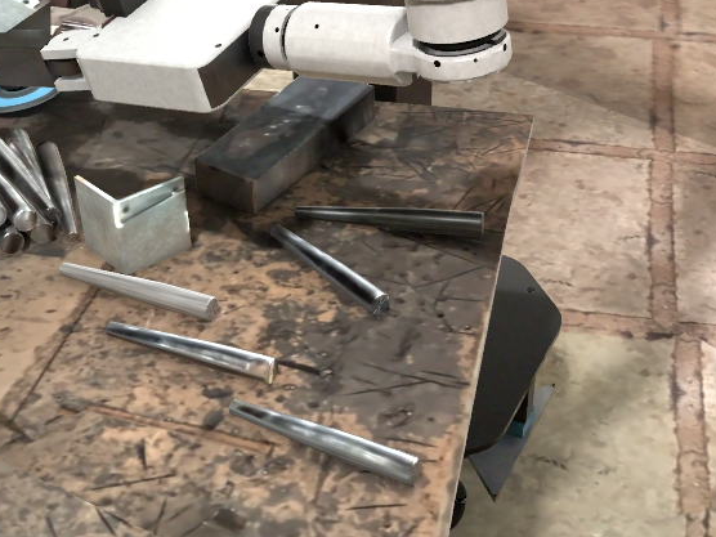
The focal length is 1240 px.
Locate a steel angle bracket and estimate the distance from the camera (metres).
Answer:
(144,244), 1.080 metres

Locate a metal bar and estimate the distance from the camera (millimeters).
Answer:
[0,157], 1193 millimeters

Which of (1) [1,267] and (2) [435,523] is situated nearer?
(2) [435,523]

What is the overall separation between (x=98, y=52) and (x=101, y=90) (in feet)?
0.100

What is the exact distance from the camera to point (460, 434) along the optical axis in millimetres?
919

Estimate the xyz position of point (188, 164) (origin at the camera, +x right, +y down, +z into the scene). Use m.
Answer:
(-0.168, -0.103, 1.235)

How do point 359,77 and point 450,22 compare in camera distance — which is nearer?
point 450,22

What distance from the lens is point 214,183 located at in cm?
117.0

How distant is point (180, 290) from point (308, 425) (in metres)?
0.195

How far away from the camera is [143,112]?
1320mm

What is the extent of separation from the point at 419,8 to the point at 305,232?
37.7 cm

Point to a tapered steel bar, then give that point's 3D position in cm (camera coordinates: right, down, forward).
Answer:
(410, 471), at (3.6, 14.2, 86.4)

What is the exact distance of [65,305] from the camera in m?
1.051

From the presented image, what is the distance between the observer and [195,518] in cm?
85.6

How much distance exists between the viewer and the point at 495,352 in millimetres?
1787

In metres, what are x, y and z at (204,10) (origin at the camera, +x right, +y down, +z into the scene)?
(-0.115, -0.192, 0.931)

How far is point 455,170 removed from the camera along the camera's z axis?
4.000 ft

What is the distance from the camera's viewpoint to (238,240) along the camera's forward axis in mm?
1127

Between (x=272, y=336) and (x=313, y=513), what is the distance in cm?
19.7

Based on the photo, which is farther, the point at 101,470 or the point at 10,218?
the point at 10,218

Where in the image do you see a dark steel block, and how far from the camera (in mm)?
[326, 124], 1223 mm

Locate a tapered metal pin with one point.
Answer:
(417,219)
